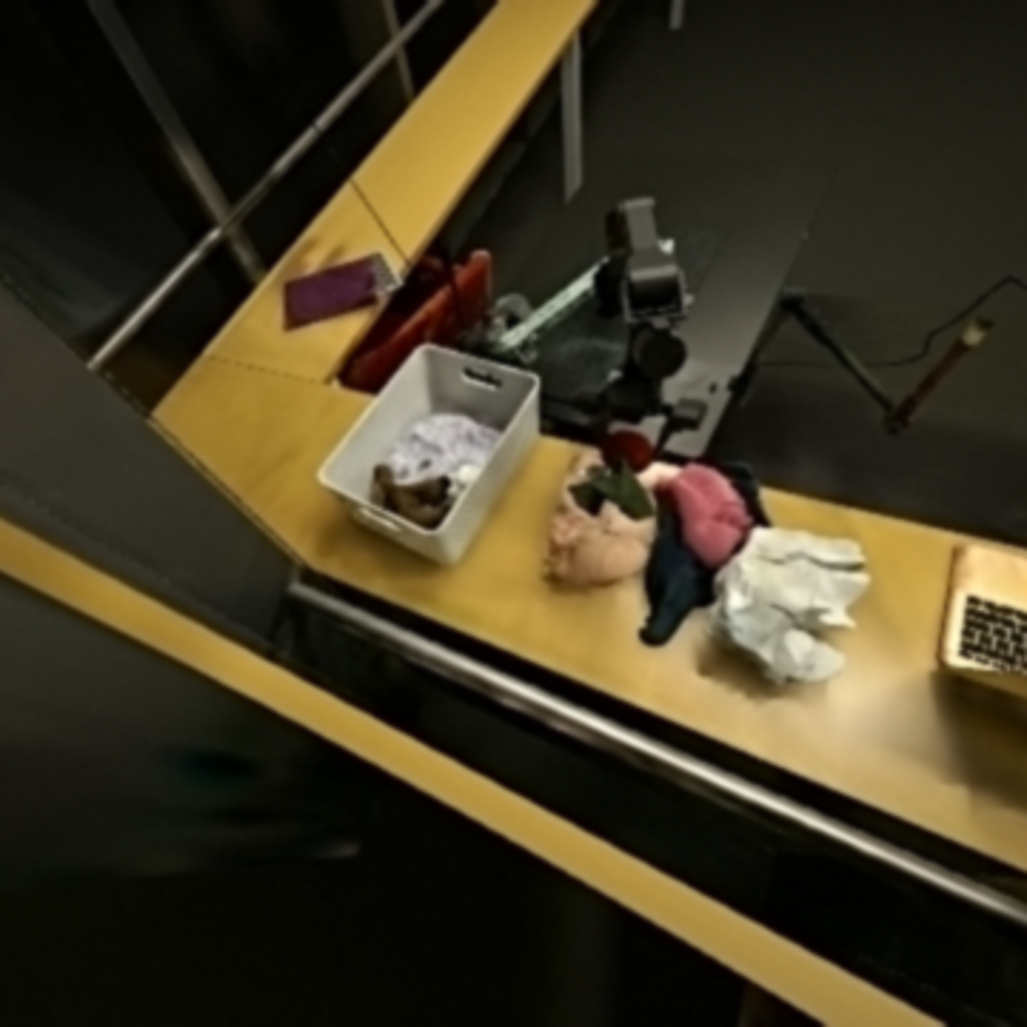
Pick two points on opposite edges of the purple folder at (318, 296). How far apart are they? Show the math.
Physical size ≈ 29.3 cm
Opposite edges: (282, 307), (376, 279)
Size in pixels = √((376 − 282)² + (307 − 279)²) = 98 px
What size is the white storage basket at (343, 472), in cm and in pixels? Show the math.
Physical size ≈ 40.4 cm
Opposite edges: (379, 530), (491, 362)
Size in pixels = √((491 − 379)² + (530 − 362)²) = 202 px
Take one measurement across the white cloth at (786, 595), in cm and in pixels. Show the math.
Physical size ≈ 23.3 cm
Opposite edges: (762, 675), (807, 531)
Size in pixels = √((807 − 762)² + (675 − 531)²) = 151 px
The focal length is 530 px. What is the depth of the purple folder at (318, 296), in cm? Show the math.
Depth = focal length × physical size ÷ size in pixels = 530 × 29.3 ÷ 98 = 158.5 cm
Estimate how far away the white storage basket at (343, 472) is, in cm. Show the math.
Depth = focal length × physical size ÷ size in pixels = 530 × 40.4 ÷ 202 = 106.0 cm
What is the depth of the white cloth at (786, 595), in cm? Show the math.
Depth = focal length × physical size ÷ size in pixels = 530 × 23.3 ÷ 151 = 81.8 cm
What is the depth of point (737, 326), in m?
1.152
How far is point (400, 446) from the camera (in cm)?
116.8
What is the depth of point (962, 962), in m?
0.592
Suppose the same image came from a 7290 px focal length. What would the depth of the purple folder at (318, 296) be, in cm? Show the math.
Depth = focal length × physical size ÷ size in pixels = 7290 × 29.3 ÷ 98 = 2179.6 cm
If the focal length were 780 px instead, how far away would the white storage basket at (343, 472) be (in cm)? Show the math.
Depth = focal length × physical size ÷ size in pixels = 780 × 40.4 ÷ 202 = 156.0 cm
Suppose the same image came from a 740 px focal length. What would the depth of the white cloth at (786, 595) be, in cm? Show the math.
Depth = focal length × physical size ÷ size in pixels = 740 × 23.3 ÷ 151 = 114.2 cm
